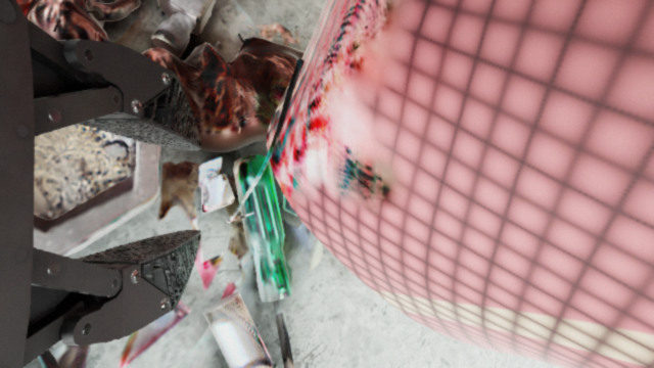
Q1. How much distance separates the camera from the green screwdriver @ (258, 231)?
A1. 22.9 centimeters

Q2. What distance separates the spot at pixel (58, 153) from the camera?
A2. 18.5 centimeters

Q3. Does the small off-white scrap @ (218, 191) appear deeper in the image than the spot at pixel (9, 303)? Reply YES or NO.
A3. YES

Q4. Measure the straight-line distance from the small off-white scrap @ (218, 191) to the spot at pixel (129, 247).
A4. 8.6 centimeters

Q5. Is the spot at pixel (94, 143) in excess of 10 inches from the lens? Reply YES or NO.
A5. NO

